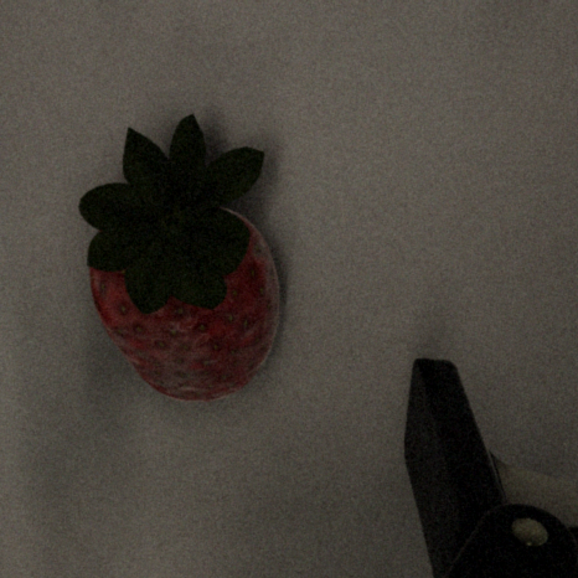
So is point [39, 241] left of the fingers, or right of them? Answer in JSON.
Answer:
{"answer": "left"}
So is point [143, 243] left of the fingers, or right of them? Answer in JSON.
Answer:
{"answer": "left"}
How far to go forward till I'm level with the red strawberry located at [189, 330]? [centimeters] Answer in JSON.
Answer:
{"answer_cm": 3.2}
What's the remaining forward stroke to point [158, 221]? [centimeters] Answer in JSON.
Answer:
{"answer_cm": 3.3}
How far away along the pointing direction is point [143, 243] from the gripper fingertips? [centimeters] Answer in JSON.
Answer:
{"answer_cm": 3.1}
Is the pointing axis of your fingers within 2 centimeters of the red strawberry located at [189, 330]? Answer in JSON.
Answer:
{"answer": true}
